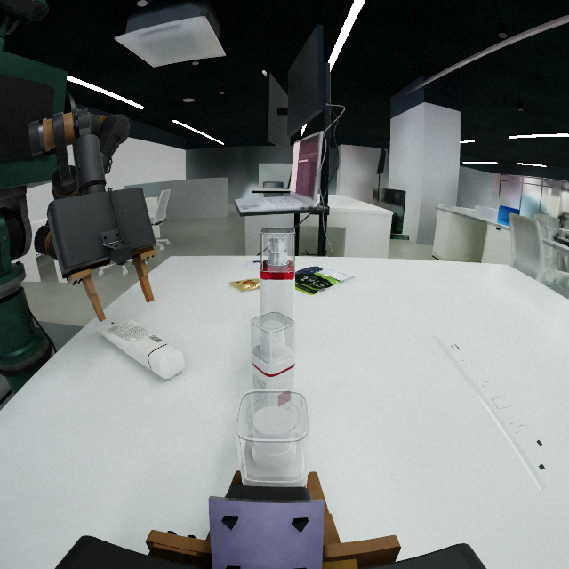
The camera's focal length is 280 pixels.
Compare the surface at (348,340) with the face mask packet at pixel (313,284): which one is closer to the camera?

the surface at (348,340)

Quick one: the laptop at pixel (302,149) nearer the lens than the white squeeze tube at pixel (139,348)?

no

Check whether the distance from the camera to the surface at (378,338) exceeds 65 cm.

no

